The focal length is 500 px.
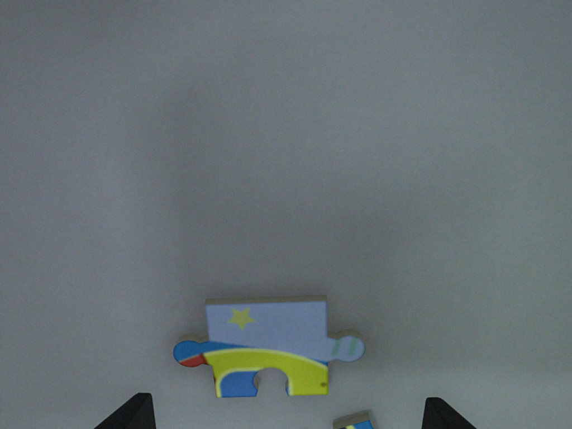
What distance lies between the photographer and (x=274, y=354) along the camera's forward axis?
0.123 m

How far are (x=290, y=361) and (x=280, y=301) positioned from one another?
0.018m

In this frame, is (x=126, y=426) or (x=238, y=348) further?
(x=238, y=348)

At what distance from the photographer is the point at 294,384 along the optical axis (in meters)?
0.126

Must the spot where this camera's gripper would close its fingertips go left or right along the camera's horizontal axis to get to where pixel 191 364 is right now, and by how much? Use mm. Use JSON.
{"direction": "left", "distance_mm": 24}

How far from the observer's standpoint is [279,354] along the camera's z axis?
12.3 centimetres

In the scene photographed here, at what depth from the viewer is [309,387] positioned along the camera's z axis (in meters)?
0.127

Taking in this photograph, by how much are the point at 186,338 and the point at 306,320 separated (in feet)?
0.098

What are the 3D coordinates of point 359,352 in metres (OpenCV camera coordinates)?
(0.018, 0.034, 0.122)

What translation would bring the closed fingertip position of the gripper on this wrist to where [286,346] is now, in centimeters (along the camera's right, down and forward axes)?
(0.0, -1.1, 1.5)

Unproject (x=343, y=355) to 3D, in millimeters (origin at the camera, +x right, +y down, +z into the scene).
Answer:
(14, 35, 123)

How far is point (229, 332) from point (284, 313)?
0.56 inches

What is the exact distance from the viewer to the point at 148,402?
0.102 metres

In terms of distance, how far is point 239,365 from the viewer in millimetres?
124

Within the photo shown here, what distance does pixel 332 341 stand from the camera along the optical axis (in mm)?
121

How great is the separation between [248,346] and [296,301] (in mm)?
17

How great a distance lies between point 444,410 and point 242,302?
4.9 centimetres

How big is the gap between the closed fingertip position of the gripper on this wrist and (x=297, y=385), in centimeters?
2.0

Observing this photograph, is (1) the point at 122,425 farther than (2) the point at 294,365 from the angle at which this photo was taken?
No

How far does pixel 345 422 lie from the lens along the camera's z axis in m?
0.133

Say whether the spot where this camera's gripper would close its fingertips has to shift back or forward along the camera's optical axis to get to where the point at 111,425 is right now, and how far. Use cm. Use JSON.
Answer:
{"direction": "back", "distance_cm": 1.9}

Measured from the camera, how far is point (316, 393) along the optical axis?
128 mm

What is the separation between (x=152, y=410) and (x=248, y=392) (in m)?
0.030

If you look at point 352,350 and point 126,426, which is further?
point 352,350

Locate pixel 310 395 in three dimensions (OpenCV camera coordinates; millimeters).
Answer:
(6, 46, 128)
